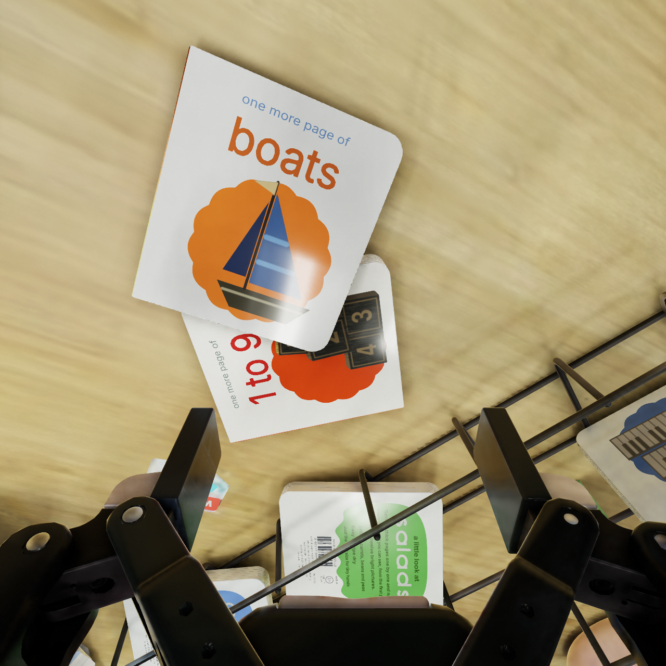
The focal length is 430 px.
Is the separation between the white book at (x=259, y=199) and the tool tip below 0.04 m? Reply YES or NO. NO
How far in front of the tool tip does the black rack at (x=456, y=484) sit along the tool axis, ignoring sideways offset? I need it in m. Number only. 0.034
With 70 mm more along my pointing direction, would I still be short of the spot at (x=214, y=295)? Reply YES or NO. NO
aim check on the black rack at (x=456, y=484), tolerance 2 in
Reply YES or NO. NO
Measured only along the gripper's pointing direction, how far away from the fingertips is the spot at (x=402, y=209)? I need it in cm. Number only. 8.0
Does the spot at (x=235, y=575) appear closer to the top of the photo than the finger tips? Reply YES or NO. NO
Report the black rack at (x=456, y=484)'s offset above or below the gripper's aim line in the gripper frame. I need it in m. down by 0.074
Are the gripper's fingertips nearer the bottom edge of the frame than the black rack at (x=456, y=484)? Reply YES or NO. NO
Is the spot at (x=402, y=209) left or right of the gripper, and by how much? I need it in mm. right by 28
